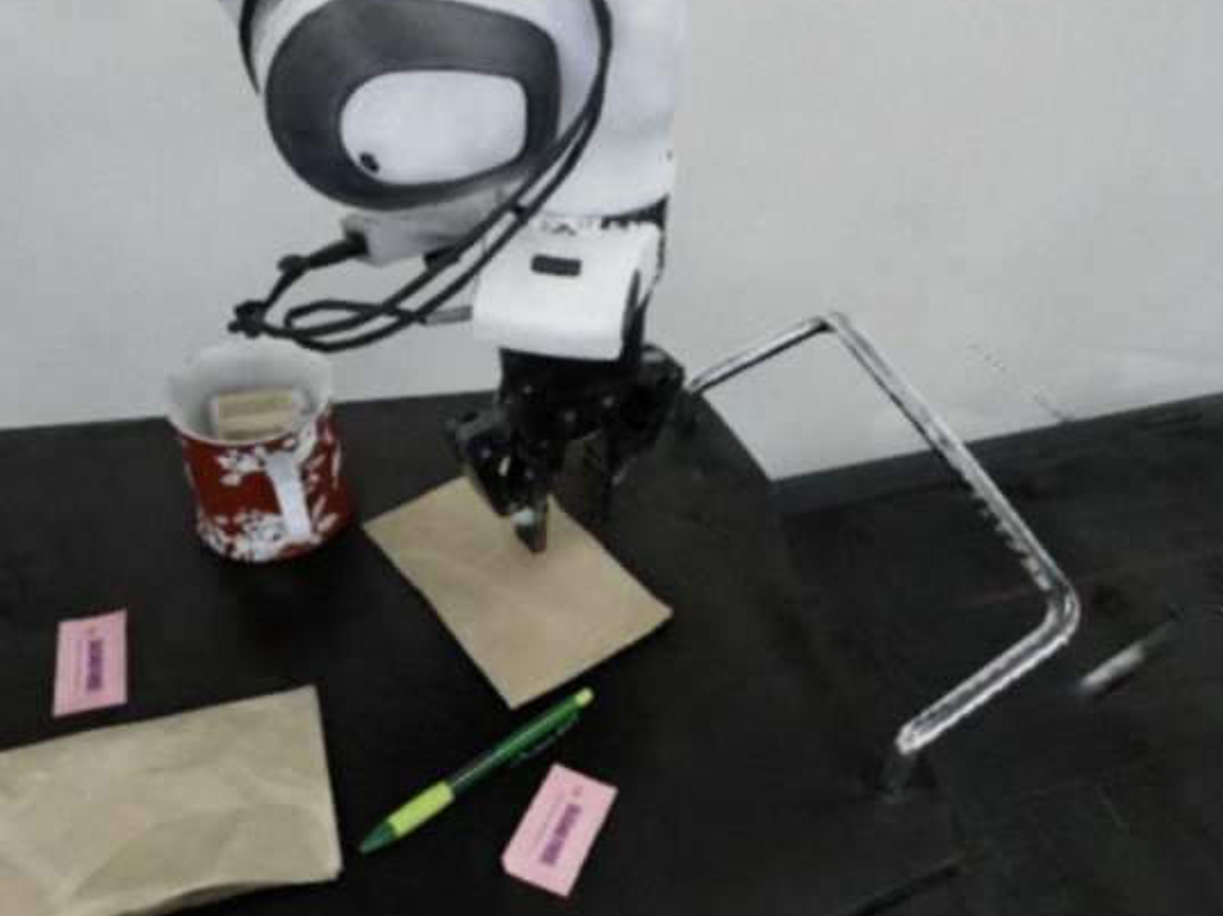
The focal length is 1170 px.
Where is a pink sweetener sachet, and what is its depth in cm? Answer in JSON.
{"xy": [547, 832], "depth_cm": 54.8}
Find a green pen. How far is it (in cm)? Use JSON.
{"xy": [506, 748], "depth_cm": 57.4}
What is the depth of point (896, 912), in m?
1.567
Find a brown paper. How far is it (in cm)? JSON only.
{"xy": [534, 607], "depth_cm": 65.1}
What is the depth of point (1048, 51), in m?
1.580
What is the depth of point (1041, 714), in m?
1.805
